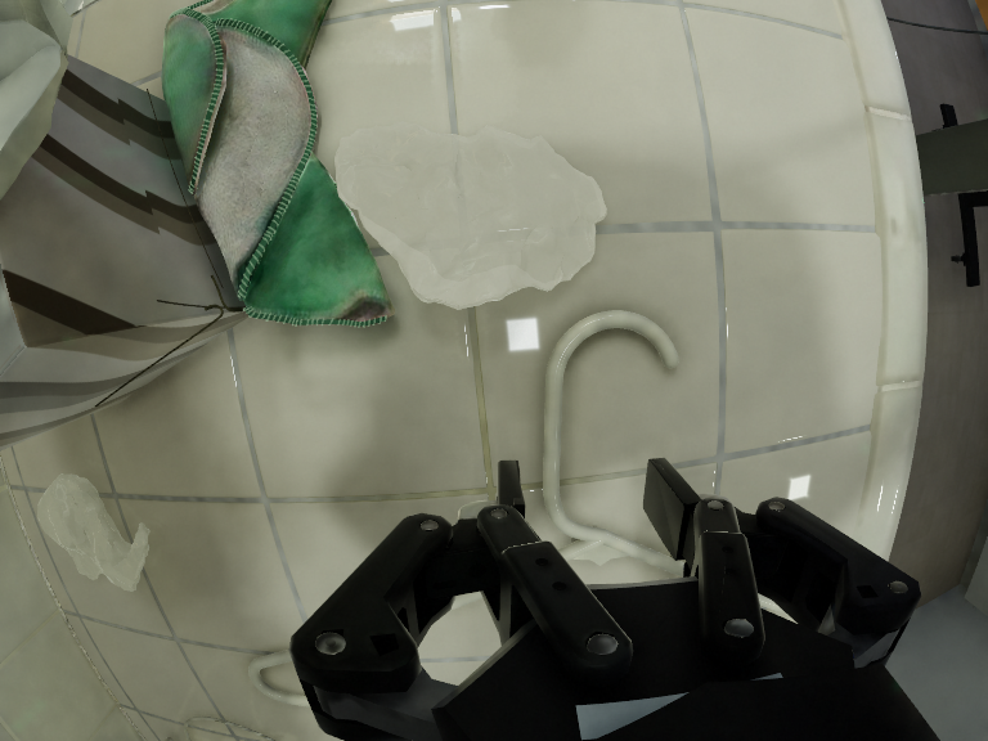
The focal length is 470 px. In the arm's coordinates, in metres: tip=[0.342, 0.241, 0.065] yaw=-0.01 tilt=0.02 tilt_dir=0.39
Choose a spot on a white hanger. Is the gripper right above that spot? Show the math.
White hanger: at (589, 547)
Going straight down, the gripper lands at: (565, 450)
Offset right in the picture ≈ 0.014 m
Offset up in the picture ≈ -0.048 m
Picture right, in the arm's axes = (cos(yaw), sin(yaw)) = (cos(-0.01), sin(-0.01)) = (1.000, -0.010)
Picture up, in the arm's axes = (-sin(yaw), cos(yaw)) = (0.010, 1.000)
Move = offset right * picture right + offset up * picture up = 0.014 * (1.000, -0.010) + (-0.048) * (0.010, 1.000) = (0.014, -0.048) m
Goal = tip + move = (0.342, 0.241) + (0.014, -0.048) = (0.356, 0.193) m
Distance to move = sqrt(0.014^2 + (-0.048)^2) = 0.050 m
Lined up (within 0.02 m)? 0.050 >= 0.02, so no
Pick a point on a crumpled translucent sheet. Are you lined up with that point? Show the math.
Crumpled translucent sheet: at (81, 504)
Going straight down, the gripper lands at: (565, 450)
Offset right in the picture ≈ -0.276 m
Offset up in the picture ≈ -0.045 m
Picture right, in the arm's axes = (cos(yaw), sin(yaw)) = (cos(-0.01), sin(-0.01)) = (1.000, -0.010)
Picture up, in the arm's axes = (-sin(yaw), cos(yaw)) = (0.010, 1.000)
Move = offset right * picture right + offset up * picture up = -0.276 * (1.000, -0.010) + (-0.045) * (0.010, 1.000) = (-0.276, -0.042) m
Goal = tip + move = (0.342, 0.241) + (-0.276, -0.042) = (0.066, 0.199) m
Distance to move = sqrt((-0.276)^2 + (-0.042)^2) = 0.279 m
Lined up (within 0.02 m)? 0.279 >= 0.02, so no
